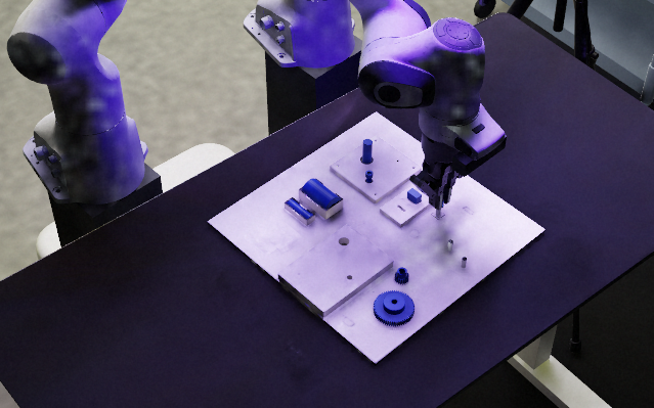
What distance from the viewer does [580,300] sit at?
5.972 feet

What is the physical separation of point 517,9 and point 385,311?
84.7 cm

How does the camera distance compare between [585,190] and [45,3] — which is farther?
[585,190]

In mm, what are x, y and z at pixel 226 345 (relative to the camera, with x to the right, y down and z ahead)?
(-148, 209, 1759)

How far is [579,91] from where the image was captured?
2.150 m

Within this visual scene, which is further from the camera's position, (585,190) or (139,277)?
(585,190)

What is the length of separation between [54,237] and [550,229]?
117.2 cm

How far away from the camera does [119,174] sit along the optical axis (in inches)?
76.29

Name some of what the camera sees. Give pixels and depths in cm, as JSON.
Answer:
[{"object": "thick blue cylinder", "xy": [325, 197], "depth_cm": 191.2}, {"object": "large blue gear", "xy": [399, 308], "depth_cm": 177.2}]

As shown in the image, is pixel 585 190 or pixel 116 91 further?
pixel 585 190

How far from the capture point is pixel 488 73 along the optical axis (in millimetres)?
2184

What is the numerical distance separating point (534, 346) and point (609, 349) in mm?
229

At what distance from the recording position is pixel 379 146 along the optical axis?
202.7cm

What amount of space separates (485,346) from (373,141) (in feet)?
1.470

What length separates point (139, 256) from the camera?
187.8 centimetres

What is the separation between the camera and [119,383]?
1.711 metres

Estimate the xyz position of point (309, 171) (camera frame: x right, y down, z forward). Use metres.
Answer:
(-0.029, -0.055, 1.998)

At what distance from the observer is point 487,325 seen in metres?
1.786
